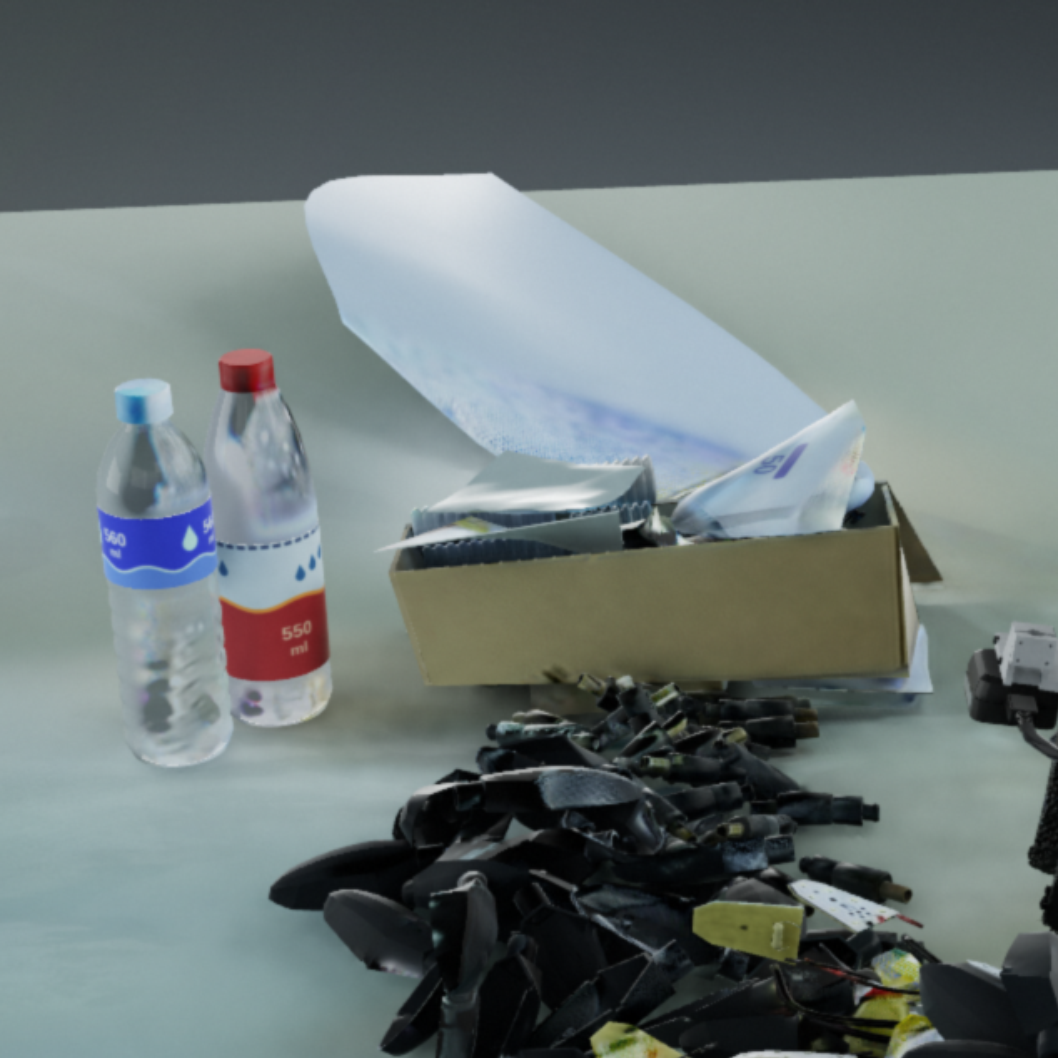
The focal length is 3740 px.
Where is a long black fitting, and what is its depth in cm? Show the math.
Location: (733, 860)
Edges: (624, 879), (793, 847)
Apparent size = sqrt((793 - 624)^2 + (879 - 847)^2) = 172 px
Physical size ≈ 8.9 cm
Depth = focal length * physical size / apparent size = 3740 * 8.9 / 172 = 193.5 cm
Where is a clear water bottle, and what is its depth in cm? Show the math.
Location: (176, 706)
Edges: (145, 424), (183, 765)
Apparent size = sqrt((183 - 145)^2 + (765 - 424)^2) = 343 px
Physical size ≈ 20.2 cm
Depth = focal length * physical size / apparent size = 3740 * 20.2 / 343 = 220.3 cm
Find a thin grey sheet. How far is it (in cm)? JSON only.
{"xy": [553, 479], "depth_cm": 224.4}
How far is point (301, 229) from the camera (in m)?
3.065
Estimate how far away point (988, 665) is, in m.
1.765
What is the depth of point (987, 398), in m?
2.659
